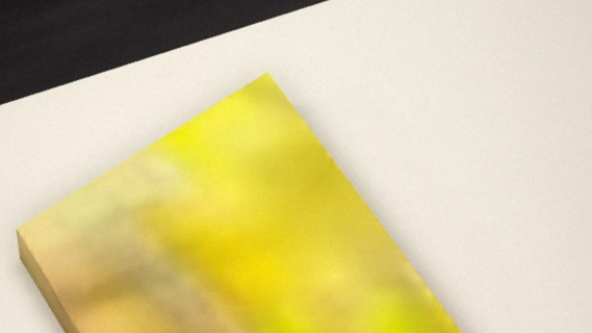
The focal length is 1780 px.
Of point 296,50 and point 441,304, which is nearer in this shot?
point 441,304

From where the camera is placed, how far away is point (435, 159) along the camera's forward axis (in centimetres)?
44.8

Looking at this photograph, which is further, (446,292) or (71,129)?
(71,129)

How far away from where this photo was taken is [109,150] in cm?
45.7

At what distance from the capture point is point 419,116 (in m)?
0.454

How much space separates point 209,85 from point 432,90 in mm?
58

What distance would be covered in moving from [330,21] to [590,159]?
0.255ft

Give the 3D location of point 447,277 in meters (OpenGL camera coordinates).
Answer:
(0.036, -0.027, -0.432)

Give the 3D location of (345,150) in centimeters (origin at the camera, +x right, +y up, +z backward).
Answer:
(1.3, 0.4, -45.1)

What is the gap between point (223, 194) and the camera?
43.2 centimetres

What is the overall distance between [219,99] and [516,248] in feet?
0.283

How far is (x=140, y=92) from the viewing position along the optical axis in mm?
465

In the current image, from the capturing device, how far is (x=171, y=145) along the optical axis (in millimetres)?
440

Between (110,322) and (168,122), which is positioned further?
(168,122)

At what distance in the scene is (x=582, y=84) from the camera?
454 millimetres

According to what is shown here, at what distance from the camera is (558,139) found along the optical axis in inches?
17.61
